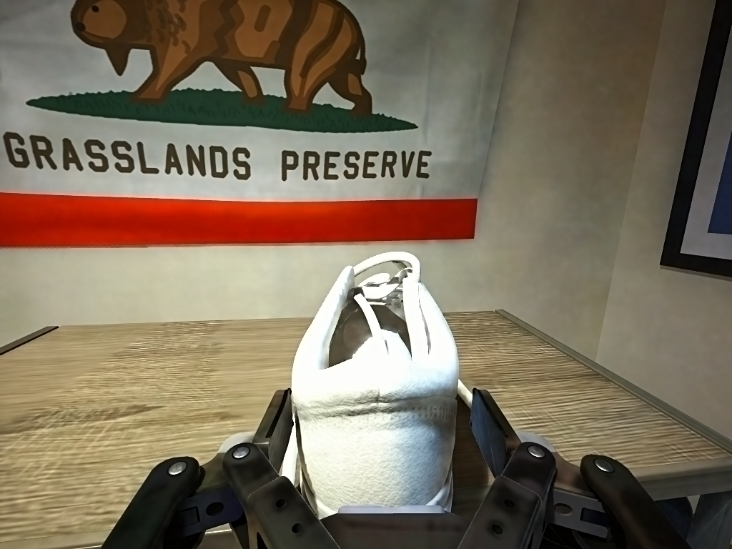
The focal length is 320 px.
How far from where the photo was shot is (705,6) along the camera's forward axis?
875 mm

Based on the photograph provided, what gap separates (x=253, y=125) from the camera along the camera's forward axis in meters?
0.826

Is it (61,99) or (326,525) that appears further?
(61,99)

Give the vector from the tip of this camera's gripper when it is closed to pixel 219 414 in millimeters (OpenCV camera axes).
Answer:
(-121, 47, 78)

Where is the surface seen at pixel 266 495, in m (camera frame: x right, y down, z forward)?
(-0.027, 0.060, 0.087)

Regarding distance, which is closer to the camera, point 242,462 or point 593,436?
point 242,462

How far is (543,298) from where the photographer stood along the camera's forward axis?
112.7 centimetres

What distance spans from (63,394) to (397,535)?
0.323 m

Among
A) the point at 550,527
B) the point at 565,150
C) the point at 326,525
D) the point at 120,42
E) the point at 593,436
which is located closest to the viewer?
the point at 326,525

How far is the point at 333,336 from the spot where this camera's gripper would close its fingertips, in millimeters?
58

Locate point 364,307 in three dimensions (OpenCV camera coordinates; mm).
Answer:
(-1, 21, 204)

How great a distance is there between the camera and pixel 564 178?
103.7 centimetres

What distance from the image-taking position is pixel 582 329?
119.1 centimetres

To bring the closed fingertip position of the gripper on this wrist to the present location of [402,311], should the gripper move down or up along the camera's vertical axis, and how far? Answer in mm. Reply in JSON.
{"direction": "up", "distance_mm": 29}

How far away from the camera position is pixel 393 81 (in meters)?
0.869

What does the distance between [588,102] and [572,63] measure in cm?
12.9

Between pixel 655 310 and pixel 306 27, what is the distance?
1.320 metres

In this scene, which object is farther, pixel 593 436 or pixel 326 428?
pixel 593 436

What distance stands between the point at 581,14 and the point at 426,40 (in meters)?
0.486

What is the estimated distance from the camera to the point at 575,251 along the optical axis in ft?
3.634

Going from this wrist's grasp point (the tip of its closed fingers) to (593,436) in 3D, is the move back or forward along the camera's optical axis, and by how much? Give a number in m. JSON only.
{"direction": "forward", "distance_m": 0.060}

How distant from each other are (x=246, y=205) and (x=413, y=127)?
513mm

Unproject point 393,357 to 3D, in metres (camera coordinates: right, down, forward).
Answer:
(0.011, 0.032, 0.125)

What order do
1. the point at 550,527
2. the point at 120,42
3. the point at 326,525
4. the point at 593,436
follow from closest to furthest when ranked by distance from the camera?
the point at 326,525 < the point at 593,436 < the point at 550,527 < the point at 120,42

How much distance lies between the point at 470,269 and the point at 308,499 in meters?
0.982

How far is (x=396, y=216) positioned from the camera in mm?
953

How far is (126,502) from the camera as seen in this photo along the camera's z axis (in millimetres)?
172
